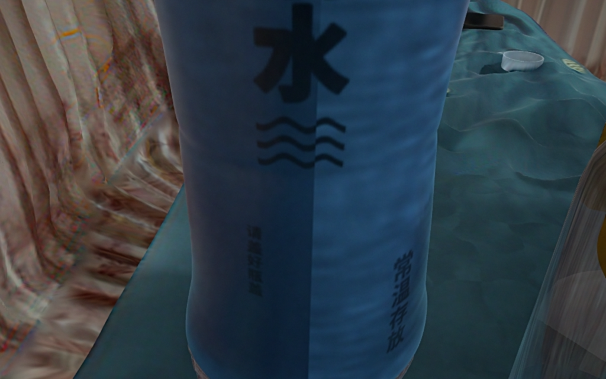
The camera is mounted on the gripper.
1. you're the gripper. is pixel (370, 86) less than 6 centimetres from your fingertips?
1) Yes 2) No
1
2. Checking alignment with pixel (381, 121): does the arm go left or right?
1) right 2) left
1
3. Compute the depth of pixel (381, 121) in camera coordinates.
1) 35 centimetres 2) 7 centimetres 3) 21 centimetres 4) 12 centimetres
4
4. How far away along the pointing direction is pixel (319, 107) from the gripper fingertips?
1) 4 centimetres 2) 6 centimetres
1
